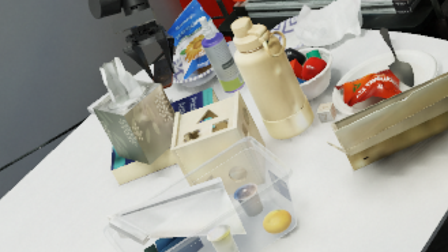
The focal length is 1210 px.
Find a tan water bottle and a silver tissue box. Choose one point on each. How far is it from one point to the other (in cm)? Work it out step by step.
Tan water bottle: at (274, 106), depth ≈ 239.9 cm
Silver tissue box: at (130, 121), depth ≈ 244.3 cm
Offset across the image ≈ 29.3 cm
Depth offset = 244.3 − 239.9 = 4.4 cm
Distance = √(offset across the image² + depth offset²) = √(29.3² + 4.4²) = 29.6 cm
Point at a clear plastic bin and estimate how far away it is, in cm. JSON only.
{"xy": [256, 225], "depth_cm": 212.9}
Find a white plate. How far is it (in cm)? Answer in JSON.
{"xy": [426, 63], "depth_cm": 244.0}
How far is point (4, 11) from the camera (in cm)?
401.7
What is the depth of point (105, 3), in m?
2.509
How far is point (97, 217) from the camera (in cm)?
249.0
